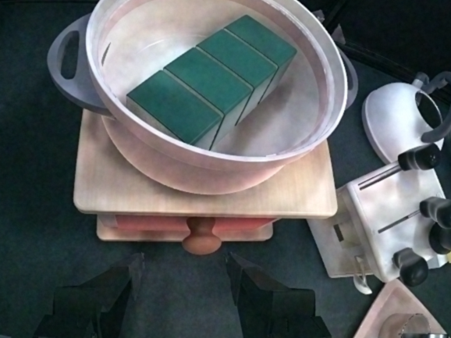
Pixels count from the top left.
the white kettle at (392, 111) left/right from fingers: 9.3 inches right.
fingertip move to the spot at (181, 275): 0.1 inches left; 1.8 inches down; 2.3 inches forward.
the spot at (18, 204) L/R of the gripper: Left.
